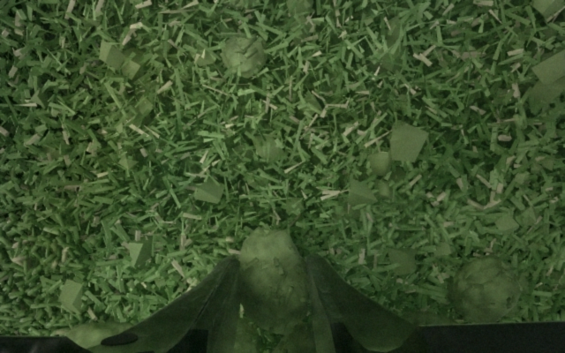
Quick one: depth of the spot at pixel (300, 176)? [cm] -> 14.2 cm
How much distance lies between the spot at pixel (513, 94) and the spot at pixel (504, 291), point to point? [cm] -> 7.2 cm
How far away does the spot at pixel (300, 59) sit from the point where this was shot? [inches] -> 5.2 in
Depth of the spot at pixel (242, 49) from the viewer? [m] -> 0.130 m
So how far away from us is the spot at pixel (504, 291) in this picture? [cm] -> 14.1 cm
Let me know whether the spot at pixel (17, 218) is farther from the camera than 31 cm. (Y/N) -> N
